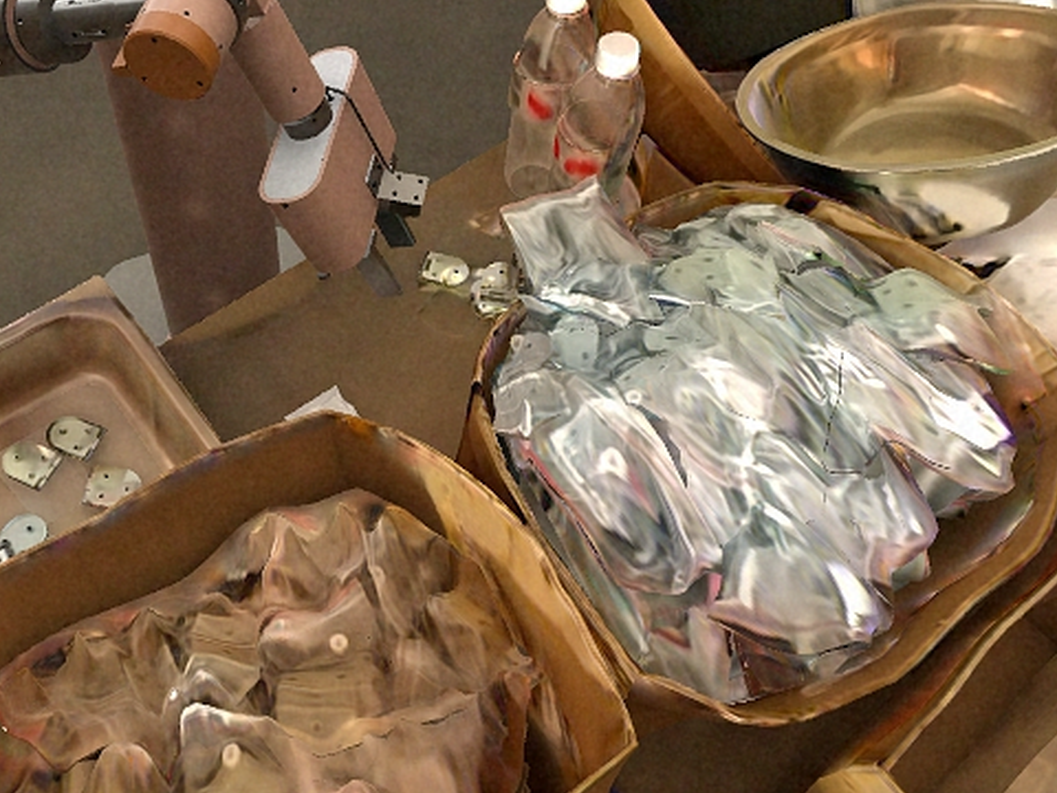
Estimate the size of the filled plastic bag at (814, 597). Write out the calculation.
True size ≈ 8.6 cm
Edges: (722, 551), (874, 627)
Apparent size = √((874 − 722)² + (627 − 551)²) = 170 px
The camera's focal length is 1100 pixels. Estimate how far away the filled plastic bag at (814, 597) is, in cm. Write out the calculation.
Depth = focal length × true size / apparent size = 1100 × 8.6 / 170 = 55.6 cm
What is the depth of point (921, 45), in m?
0.830
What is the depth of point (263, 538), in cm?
63.7
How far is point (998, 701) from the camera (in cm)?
78.5
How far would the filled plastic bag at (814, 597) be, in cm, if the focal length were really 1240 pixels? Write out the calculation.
Depth = focal length × true size / apparent size = 1240 × 8.6 / 170 = 62.7 cm
